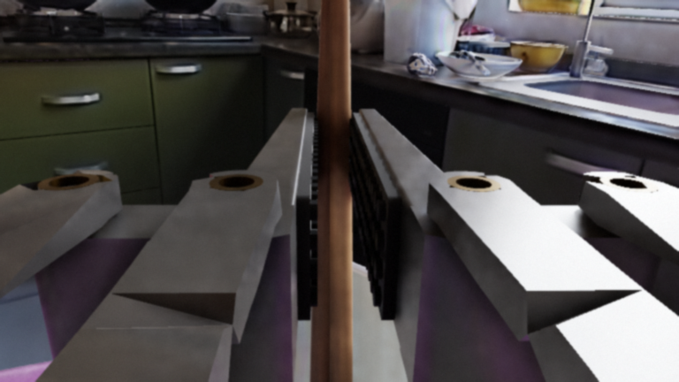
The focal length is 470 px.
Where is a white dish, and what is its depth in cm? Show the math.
Position in the image: (490, 65)
Edges: (440, 60), (512, 69)
Span in pixels = sqrt((512 - 440)^2 + (69 - 60)^2) = 73 px
Actual span ≈ 17.3 cm
Depth = focal length * actual span / span in pixels = 470 * 17.3 / 73 = 111.4 cm
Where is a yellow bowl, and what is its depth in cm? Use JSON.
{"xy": [543, 57], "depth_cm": 127.4}
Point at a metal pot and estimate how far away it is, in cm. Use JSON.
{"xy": [299, 26], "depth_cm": 194.0}
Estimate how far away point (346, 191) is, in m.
0.134
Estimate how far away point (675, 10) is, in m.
1.286
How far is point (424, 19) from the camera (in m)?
1.254
